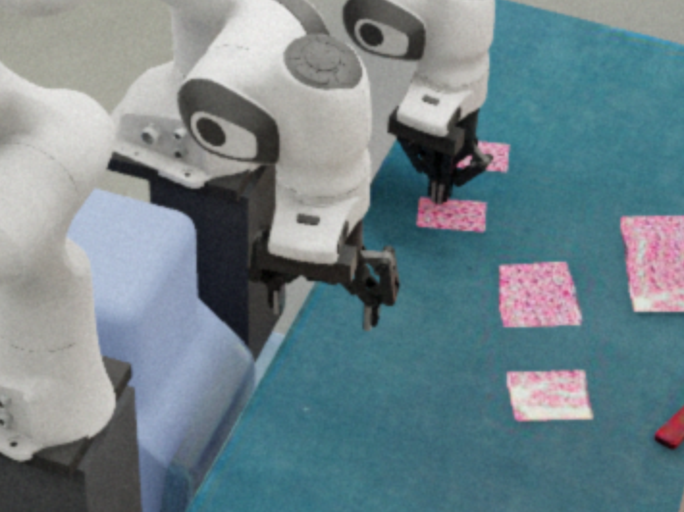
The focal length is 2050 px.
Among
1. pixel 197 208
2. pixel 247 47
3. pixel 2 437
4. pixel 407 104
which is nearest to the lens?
pixel 247 47

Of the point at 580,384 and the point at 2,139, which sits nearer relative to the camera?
the point at 2,139

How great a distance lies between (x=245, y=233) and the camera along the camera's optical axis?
2.69 m

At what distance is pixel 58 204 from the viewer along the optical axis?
6.818 feet

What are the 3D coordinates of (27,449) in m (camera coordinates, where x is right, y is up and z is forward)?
(-0.352, -0.217, 2.290)

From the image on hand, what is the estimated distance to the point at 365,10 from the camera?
95.37 inches

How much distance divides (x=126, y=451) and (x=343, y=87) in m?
0.77

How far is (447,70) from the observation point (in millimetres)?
2443

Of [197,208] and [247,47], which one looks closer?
[247,47]

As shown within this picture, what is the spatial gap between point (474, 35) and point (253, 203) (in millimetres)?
427

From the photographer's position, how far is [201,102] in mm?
1854

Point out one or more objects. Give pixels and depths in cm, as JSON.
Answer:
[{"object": "pink strip", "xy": [552, 281], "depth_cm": 254.5}, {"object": "pink card", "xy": [447, 210], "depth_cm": 263.7}, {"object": "pink speckled rectangle", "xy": [659, 230], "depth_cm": 262.1}]

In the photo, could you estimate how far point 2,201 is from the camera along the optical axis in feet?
6.68

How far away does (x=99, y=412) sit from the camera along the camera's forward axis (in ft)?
7.61

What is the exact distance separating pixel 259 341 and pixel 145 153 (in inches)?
14.17

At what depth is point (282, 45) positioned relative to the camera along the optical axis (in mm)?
1894

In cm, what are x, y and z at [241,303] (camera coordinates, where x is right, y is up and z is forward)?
(-13.6, -6.4, 278.3)

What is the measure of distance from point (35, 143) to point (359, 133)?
0.41 meters
